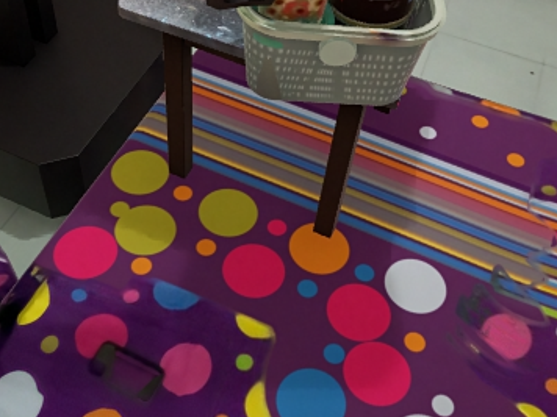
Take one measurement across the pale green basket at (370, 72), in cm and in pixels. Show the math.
Physical size ≈ 29.3 cm
Opposite edges: (246, 72), (444, 23)
Size in the image = √((444 − 246)² + (72 − 23)²) = 204 px
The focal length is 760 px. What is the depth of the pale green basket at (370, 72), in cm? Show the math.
Depth = focal length × physical size ÷ size in the image = 760 × 29.3 ÷ 204 = 109.2 cm
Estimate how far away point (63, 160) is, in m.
1.673
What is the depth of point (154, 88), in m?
1.948
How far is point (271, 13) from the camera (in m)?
1.039
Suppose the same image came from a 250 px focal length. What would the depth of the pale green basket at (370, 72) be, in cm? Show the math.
Depth = focal length × physical size ÷ size in the image = 250 × 29.3 ÷ 204 = 35.9 cm
